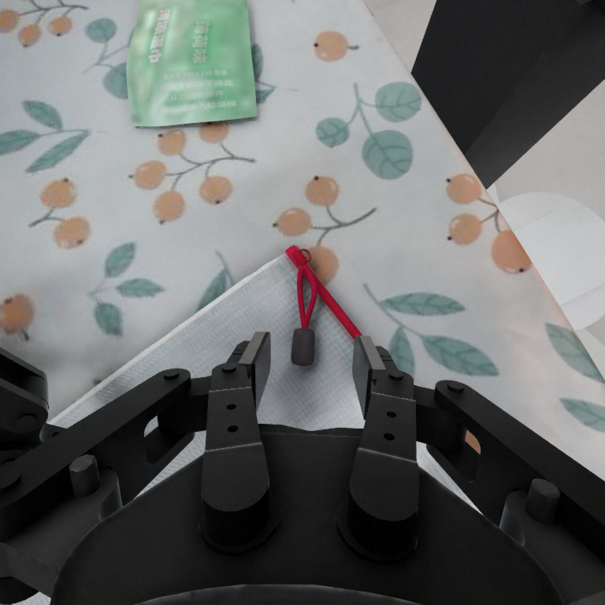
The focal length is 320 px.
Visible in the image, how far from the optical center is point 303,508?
0.205 feet

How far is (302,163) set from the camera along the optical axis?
0.206 metres

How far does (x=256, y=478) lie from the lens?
0.059 m

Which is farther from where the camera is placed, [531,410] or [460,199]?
[460,199]

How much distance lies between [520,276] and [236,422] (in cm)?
18.9

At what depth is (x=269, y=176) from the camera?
20.6 cm

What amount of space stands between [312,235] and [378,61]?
0.130 m

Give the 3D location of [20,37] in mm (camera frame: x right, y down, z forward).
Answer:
(-201, -188, 228)

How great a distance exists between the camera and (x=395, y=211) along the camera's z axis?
199 millimetres

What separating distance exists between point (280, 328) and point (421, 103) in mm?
173

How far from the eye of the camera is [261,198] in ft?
0.668

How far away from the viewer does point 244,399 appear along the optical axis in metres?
0.087

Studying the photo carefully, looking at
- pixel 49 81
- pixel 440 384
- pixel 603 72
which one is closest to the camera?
pixel 440 384

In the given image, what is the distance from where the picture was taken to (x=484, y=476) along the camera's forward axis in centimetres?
8.7

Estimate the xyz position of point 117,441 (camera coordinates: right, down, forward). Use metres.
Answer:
(-0.047, 0.036, 0.082)

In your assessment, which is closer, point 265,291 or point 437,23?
point 265,291

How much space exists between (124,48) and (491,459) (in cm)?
31.3

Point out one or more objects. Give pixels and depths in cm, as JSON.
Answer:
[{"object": "green flat packet", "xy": [186, 69], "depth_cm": 21.0}]
